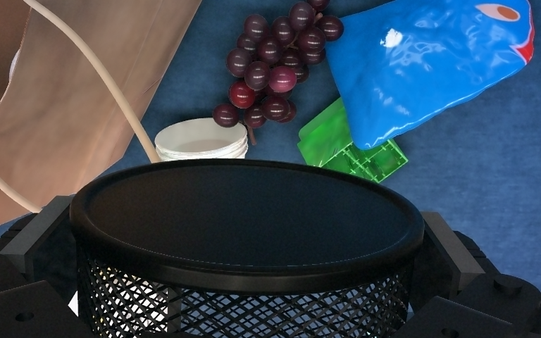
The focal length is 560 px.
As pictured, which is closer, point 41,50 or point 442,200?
point 41,50

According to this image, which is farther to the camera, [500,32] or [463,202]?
[463,202]

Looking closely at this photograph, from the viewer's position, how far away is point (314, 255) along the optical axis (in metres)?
0.11

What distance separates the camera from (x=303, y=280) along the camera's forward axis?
9.9 cm

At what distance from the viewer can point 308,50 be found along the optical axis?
0.44 meters

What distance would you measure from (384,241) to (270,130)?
38.7 centimetres

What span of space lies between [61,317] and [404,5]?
39.8 centimetres

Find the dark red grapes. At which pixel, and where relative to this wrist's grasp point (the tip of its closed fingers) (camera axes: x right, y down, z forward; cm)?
(302, 40), offset (3.1, -11.6, 28.1)

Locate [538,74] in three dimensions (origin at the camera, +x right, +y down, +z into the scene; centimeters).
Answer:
(22.2, -7.9, 46.7)

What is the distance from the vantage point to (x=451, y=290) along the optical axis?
0.11m

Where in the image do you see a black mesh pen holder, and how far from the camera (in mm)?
(190, 229), 119 mm

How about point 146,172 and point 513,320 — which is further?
point 146,172

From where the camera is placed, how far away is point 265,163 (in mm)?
174

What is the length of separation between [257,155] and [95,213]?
0.39 metres

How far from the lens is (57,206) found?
5.31 inches

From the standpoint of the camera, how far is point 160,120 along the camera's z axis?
50.9 centimetres

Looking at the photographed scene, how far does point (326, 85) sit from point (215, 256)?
0.39m

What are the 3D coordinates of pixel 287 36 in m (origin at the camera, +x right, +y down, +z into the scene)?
(0.014, -0.105, 0.446)

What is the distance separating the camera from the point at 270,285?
0.322 ft
